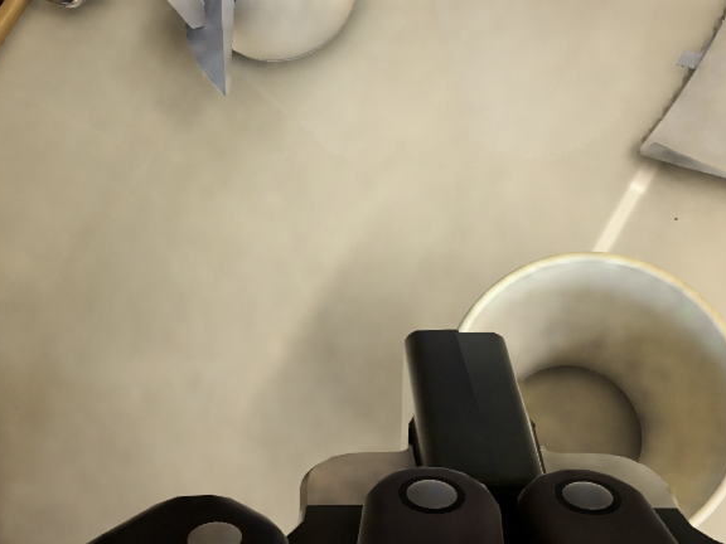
Quick one: how much further out is the surface at column 250, row 467 than the surface at column 499, row 427 in cm?
Answer:
30.2
Please tell me whether the surface at column 116, row 125 or the surface at column 479, row 373 is farther from the camera.
Answer:
surface at column 116, row 125
The surface at column 212, row 385: how much farther than the surface at column 595, row 321 in cm?
Answer:
8.1
Estimate the real-world distance between the surface at column 479, row 373 and the surface at column 212, row 385. In cm, please.
Answer:
31.6
How far back from the lens is the surface at column 546, row 115 in cm?
Answer:
42.4
Please estimate how far the surface at column 595, row 321 lies from the surface at column 499, row 427. In cm, please.
Answer:
24.3
